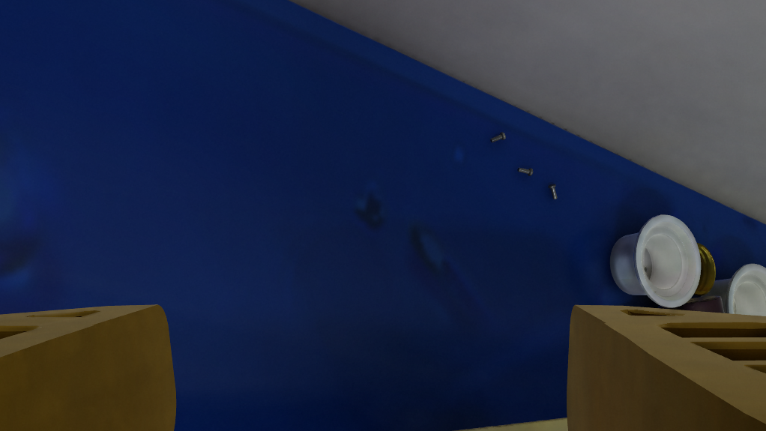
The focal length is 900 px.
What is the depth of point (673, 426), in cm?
5.1
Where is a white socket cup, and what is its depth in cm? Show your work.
Pixel: (668, 250)
Opposite edges: (622, 290), (696, 242)
Size in pixels = √((696 − 622)² + (290 − 242)²) = 88 px
True size ≈ 4.7 cm
Depth = focal length × true size ÷ size in pixels = 900 × 4.7 ÷ 88 = 48.1 cm
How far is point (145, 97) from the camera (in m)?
0.361
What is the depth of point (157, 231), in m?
0.356
